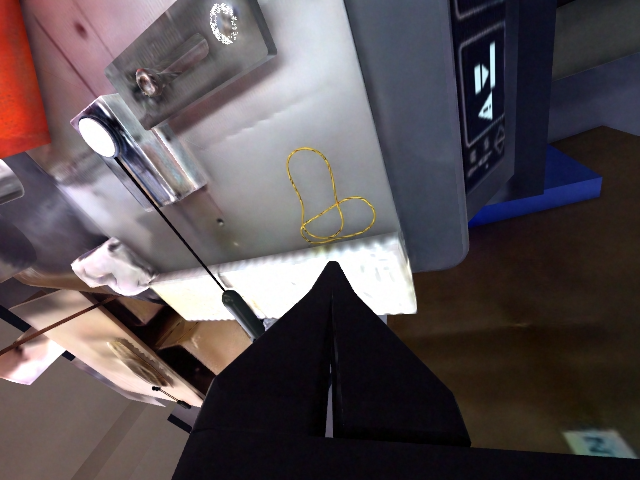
Determine whether the white rag near (122,268) is located at a distance greater than 60 centimetres from the camera. Yes or no?
no
Depth-wise, which is further back, the thin black rod near (232,301) or the metal clamp bar near (251,37)?
the thin black rod
dist the surface at (253,244) to the white rag near (122,268)? Round it.
~17 centimetres
